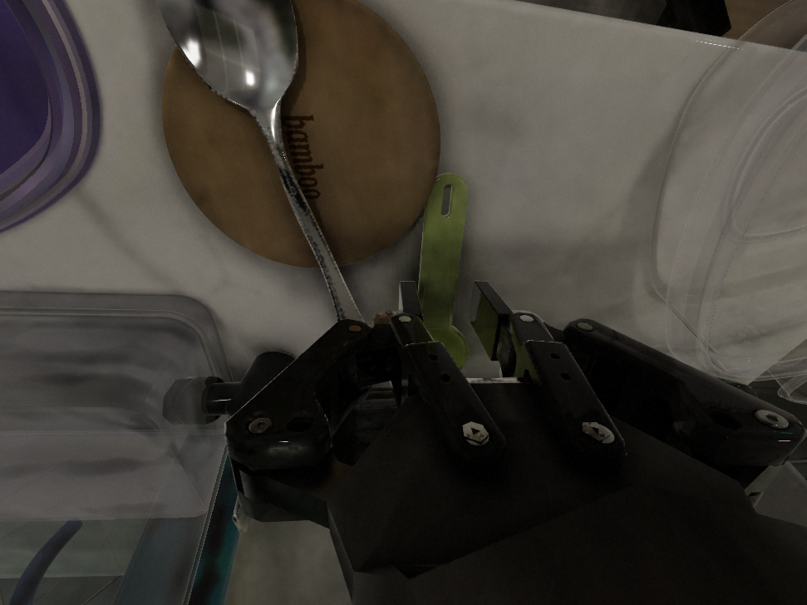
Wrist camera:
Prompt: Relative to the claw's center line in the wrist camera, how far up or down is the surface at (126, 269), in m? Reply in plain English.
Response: In the wrist camera image, the vertical offset of the surface at (126, 269) from the gripper's pointing line is 0.014 m up.

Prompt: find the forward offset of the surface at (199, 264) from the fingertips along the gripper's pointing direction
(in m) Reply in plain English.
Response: The along-axis distance from the fingertips to the surface at (199, 264) works out to 0.008 m.

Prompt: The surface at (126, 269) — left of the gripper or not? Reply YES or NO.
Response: YES

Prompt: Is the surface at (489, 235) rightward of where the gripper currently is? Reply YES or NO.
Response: YES

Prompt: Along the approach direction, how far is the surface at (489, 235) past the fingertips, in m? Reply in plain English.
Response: The surface at (489, 235) lies ahead of the gripper tips, along the gripper axis, by 0.007 m.

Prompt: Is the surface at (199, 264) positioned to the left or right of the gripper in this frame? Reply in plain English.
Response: To line up with the surface at (199, 264), the gripper must shift left.

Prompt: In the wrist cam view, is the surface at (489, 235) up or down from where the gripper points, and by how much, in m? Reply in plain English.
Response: The up/down move of the end effector in its own frame that lines it up with the surface at (489, 235) is 0.030 m up.

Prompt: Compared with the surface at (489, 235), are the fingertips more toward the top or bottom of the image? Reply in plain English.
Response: The fingertips are nearer the bottom of the image than the surface at (489, 235).

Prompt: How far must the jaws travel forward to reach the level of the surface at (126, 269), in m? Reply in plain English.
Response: The forward offset of the surface at (126, 269) from the gripper's fingertips along the gripper's pointing direction is 0.008 m.

